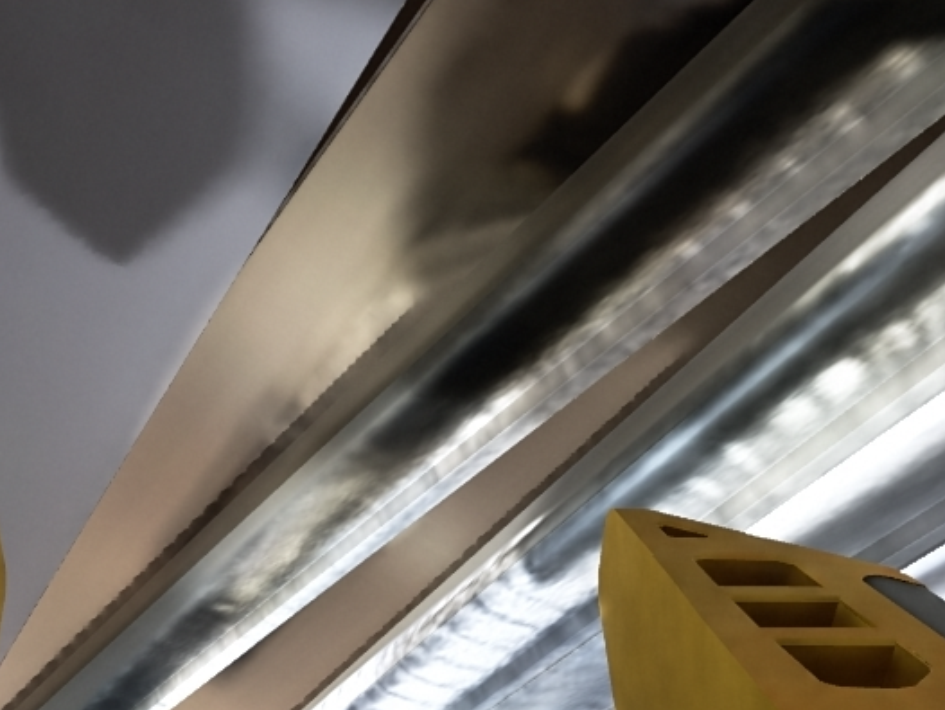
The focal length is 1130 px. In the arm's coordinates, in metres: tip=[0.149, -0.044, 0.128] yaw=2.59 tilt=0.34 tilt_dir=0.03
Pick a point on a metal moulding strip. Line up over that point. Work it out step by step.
Metal moulding strip: pixel (827, 31)
Going straight down, the gripper lands at: (413, 277)
Offset right in the picture ≈ 0.052 m
Offset up in the picture ≈ 0.058 m
Picture right, in the arm's axes = (cos(yaw), sin(yaw)) = (cos(2.59), sin(2.59)) = (-0.852, 0.524)
Picture up, in the arm's axes = (-sin(yaw), cos(yaw)) = (-0.524, -0.852)
Move = offset right × picture right + offset up × picture up = 0.052 × (-0.852, 0.524) + 0.058 × (-0.524, -0.852) = (-0.075, -0.022) m
Goal = tip + move = (0.149, -0.044) + (-0.075, -0.022) = (0.074, -0.066) m
Length of the move = √((-0.075)² + (-0.022)²) = 0.078 m
Already lined up (within 0.02 m)? 0.078 ≥ 0.02, so no
